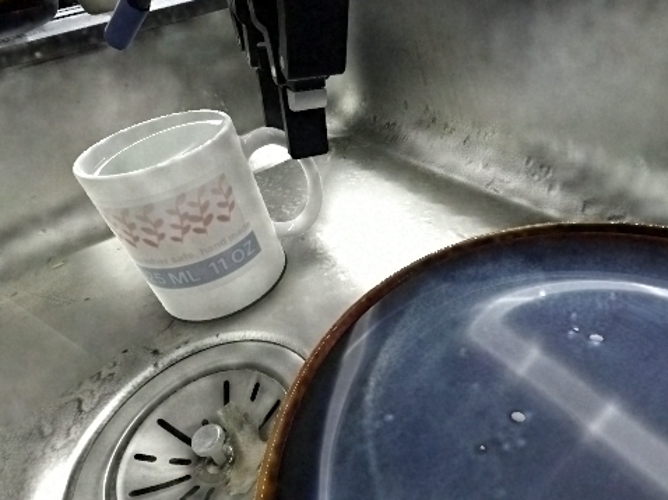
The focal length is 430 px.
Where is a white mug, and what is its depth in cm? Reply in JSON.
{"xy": [137, 179], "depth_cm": 19.2}
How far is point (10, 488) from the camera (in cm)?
17.9
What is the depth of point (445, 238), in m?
0.270
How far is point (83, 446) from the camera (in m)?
0.200
